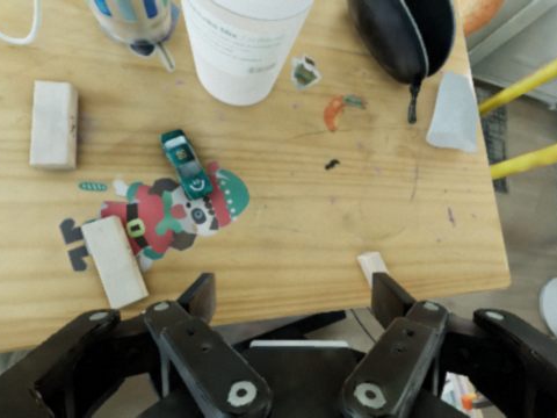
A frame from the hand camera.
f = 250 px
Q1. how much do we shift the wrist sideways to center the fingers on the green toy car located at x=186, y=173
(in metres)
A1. 0.098 metres left to line up with the green toy car located at x=186, y=173.

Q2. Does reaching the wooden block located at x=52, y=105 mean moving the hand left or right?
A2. Looks like left.

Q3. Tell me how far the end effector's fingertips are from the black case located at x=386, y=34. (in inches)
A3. The black case located at x=386, y=34 is 12.2 inches away.

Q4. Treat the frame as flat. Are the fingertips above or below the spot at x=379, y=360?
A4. In the frame, the fingertips are above the spot at x=379, y=360.

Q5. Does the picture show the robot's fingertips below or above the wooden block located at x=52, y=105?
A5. In the picture, the robot's fingertips are below the wooden block located at x=52, y=105.

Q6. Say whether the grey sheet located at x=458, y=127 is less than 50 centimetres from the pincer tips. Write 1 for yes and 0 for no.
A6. 1

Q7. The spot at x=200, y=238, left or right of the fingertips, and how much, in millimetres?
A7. About 88 millimetres left, I think.

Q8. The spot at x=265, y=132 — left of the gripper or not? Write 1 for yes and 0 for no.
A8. 1

